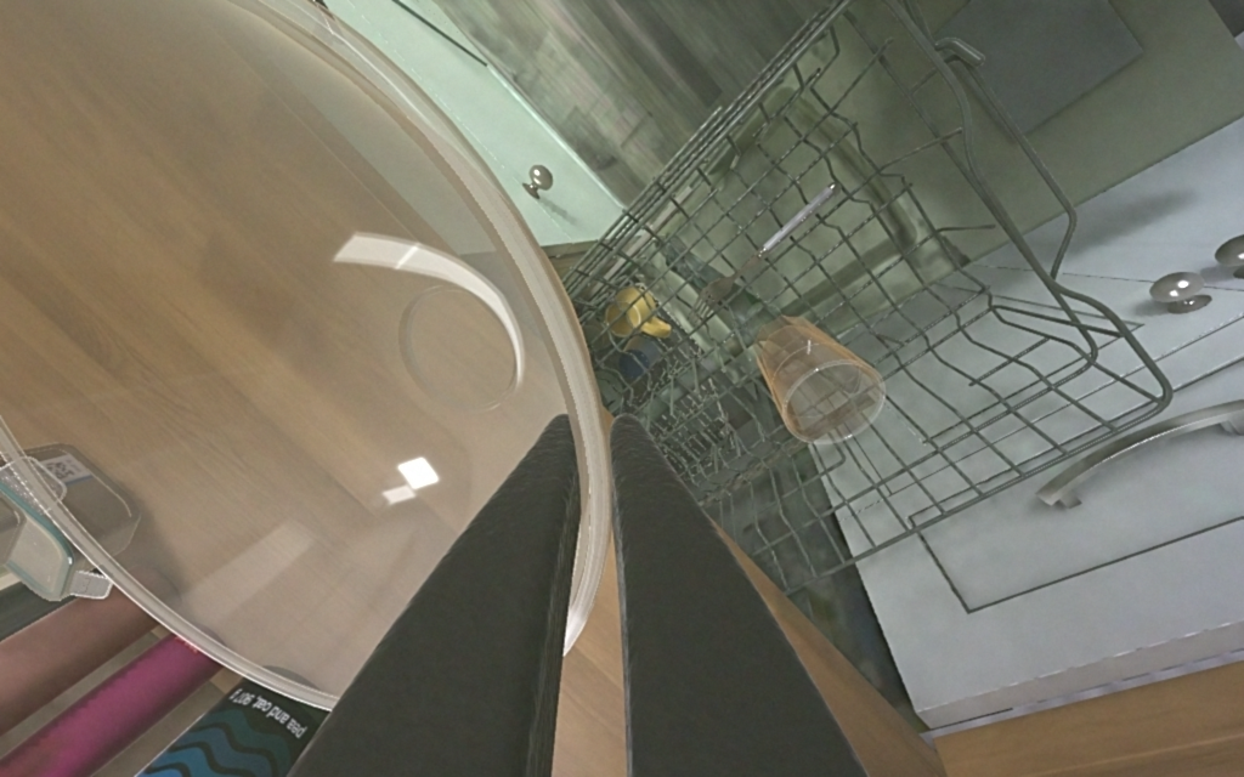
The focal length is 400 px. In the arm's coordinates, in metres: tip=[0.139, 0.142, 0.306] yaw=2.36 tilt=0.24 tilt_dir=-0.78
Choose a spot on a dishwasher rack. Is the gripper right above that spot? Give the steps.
Dishwasher rack: at (714, 362)
Going straight down, the gripper lands at: (701, 279)
Error right in the image ≈ 0.023 m
Error up in the image ≈ -0.097 m
Image right, in the arm's axes = (cos(yaw), sin(yaw)) = (cos(2.36), sin(2.36)) = (-0.710, 0.704)
Image up, in the arm's axes = (-sin(yaw), cos(yaw)) = (-0.704, -0.710)
Move = error right × image right + error up × image up = 0.023 × (-0.710, 0.704) + (-0.097) × (-0.704, -0.710) = (0.052, 0.085) m
New position = tip + move = (0.139, 0.142) + (0.052, 0.085) = (0.191, 0.227) m
Distance to move = √(0.052² + 0.085²) = 0.100 m
Lined up (within 0.02 m)? 0.100 ≥ 0.02, so no
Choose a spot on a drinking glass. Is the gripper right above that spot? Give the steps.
Drinking glass: at (815, 413)
Going straight down, the gripper lands at: (701, 279)
Error right in the image ≈ 0.124 m
Error up in the image ≈ -0.119 m
Image right, in the arm's axes = (cos(yaw), sin(yaw)) = (cos(2.36), sin(2.36)) = (-0.710, 0.704)
Image up, in the arm's axes = (-sin(yaw), cos(yaw)) = (-0.704, -0.710)
Move = error right × image right + error up × image up = 0.124 × (-0.710, 0.704) + (-0.119) × (-0.704, -0.710) = (-0.004, 0.172) m
New position = tip + move = (0.139, 0.142) + (-0.004, 0.172) = (0.135, 0.314) m
Distance to move = √((-0.004)² + 0.172²) = 0.172 m
Lined up (within 0.02 m)? 0.172 ≥ 0.02, so no
